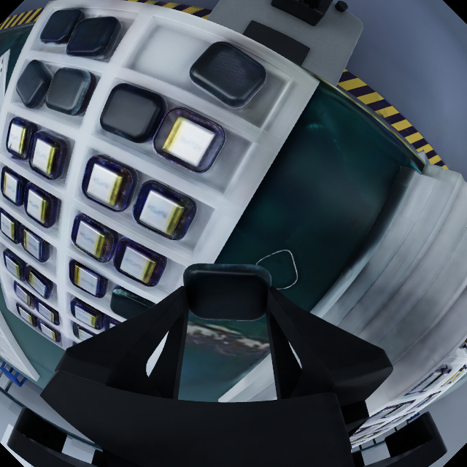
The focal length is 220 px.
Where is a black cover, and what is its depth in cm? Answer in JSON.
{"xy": [209, 295], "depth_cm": 10.9}
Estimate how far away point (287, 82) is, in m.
0.13
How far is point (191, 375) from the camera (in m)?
0.28
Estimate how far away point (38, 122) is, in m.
0.12
